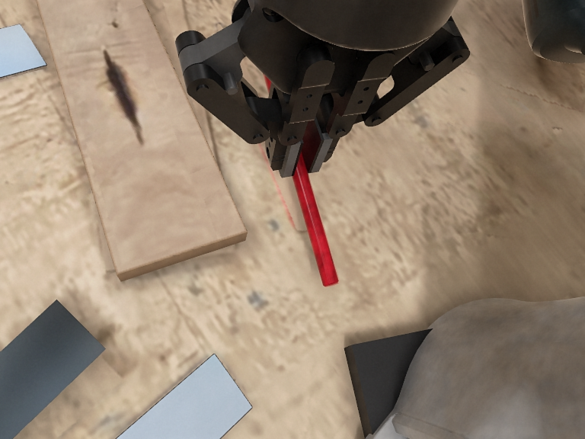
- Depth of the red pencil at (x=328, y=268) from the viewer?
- That's 26.9 cm.
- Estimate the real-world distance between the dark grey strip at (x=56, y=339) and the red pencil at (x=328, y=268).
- The distance is about 14.0 cm.
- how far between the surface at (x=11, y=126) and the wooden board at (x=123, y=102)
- Best guess: 7.1 cm.
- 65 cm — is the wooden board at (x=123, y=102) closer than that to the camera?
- yes
